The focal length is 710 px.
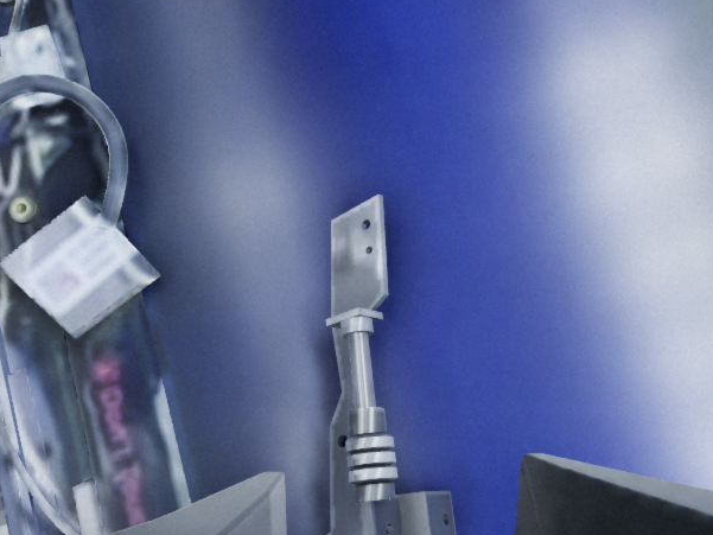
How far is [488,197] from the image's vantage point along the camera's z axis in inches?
5.82

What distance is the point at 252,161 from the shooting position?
149 mm

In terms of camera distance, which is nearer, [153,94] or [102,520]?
[102,520]

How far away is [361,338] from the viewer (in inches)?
5.06

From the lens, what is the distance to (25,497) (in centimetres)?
13.3

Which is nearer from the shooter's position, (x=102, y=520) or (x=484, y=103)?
(x=102, y=520)

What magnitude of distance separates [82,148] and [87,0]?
3.2 centimetres

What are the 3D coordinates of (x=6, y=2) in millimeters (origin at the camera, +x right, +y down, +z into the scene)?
(-76, -57, 158)

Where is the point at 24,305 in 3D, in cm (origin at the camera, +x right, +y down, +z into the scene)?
(-6.8, 0.8, 14.5)

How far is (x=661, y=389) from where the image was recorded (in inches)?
5.48

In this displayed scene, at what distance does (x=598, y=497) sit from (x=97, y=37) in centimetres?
14.0

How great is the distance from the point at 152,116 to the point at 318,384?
66mm

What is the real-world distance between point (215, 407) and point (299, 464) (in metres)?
0.020

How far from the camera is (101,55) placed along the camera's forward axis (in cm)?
15.5

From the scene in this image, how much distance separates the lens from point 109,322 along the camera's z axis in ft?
0.465

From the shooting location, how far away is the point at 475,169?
0.149 metres

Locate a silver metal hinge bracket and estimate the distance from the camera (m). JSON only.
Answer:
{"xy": [363, 529], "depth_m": 0.125}
